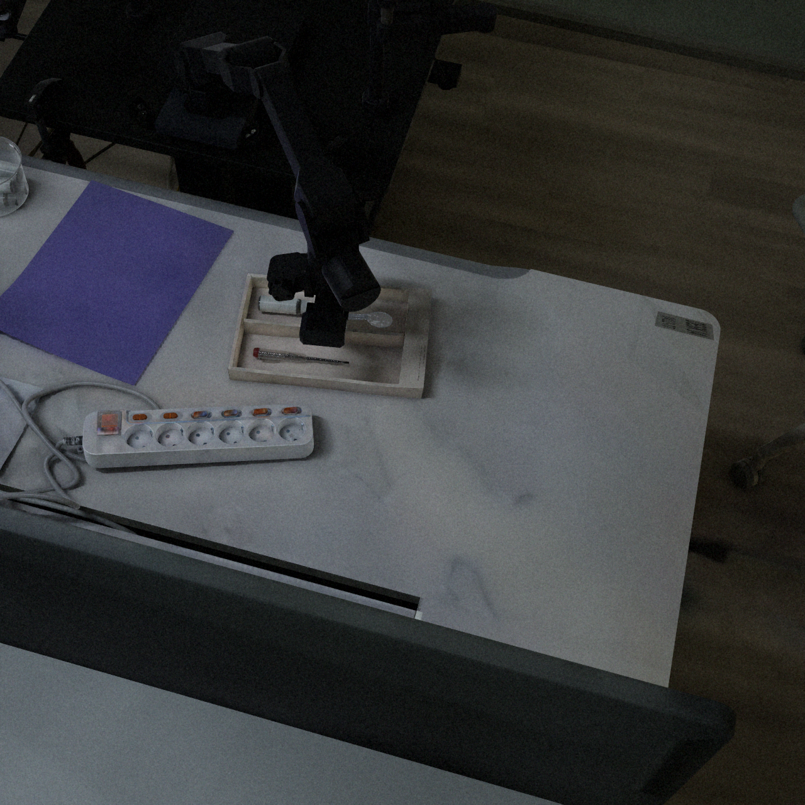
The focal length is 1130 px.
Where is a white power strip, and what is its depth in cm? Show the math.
Location: (265, 424)
Endpoints: (63, 440), (313, 429)
Size in pixels = sqrt((313 - 63)^2 + (440 - 429)^2) = 250 px
Real size ≈ 34.1 cm
Distance = focal length * real size / size in pixels = 1130 * 34.1 / 250 = 154.1 cm
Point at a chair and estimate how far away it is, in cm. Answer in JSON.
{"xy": [745, 468], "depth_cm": 236.6}
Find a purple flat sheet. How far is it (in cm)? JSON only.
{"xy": [120, 292], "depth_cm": 171.7}
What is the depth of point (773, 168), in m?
2.92
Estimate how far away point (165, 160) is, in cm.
284.0
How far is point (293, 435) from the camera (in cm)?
157.2
